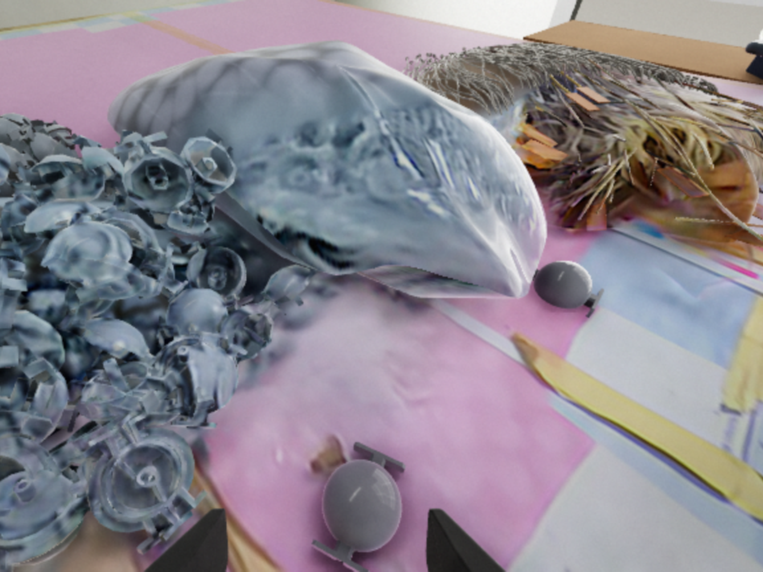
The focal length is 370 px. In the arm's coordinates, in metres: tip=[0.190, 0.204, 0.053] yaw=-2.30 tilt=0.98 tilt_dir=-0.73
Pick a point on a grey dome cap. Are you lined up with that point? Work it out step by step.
Grey dome cap: pixel (355, 524)
Where the gripper would land if lowered vertically: (328, 549)
Gap right in the image: about 0.008 m
Gap up in the image: about 0.005 m
Image right, in the arm's axes = (cos(yaw), sin(yaw)) = (cos(-2.30), sin(-2.30)) = (-0.666, -0.746)
Image up, in the arm's axes = (-sin(yaw), cos(yaw)) = (0.746, -0.666)
Move = gap right * image right + gap up * image up = 0.008 * (-0.666, -0.746) + 0.005 * (0.746, -0.666) = (-0.002, -0.009) m
New position = tip + move = (0.190, 0.204) + (-0.002, -0.009) = (0.188, 0.195) m
Length of the move = sqrt((-0.002)^2 + (-0.009)^2) = 0.009 m
Lined up (within 0.02 m)? 0.009 < 0.02, so yes
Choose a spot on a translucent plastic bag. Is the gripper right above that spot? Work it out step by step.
Translucent plastic bag: pixel (318, 125)
Where the gripper would land if lowered vertically: (328, 549)
Gap right in the image: about -0.004 m
Gap up in the image: about 0.137 m
Image right, in the arm's axes = (cos(yaw), sin(yaw)) = (cos(-2.30), sin(-2.30)) = (-0.666, -0.746)
Image up, in the arm's axes = (-sin(yaw), cos(yaw)) = (0.746, -0.666)
Move = gap right * image right + gap up * image up = -0.004 * (-0.666, -0.746) + 0.137 * (0.746, -0.666) = (0.105, -0.088) m
New position = tip + move = (0.190, 0.204) + (0.105, -0.088) = (0.295, 0.116) m
Length of the move = sqrt(0.105^2 + (-0.088)^2) = 0.137 m
Lined up (within 0.02 m)? 0.137 >= 0.02, so no
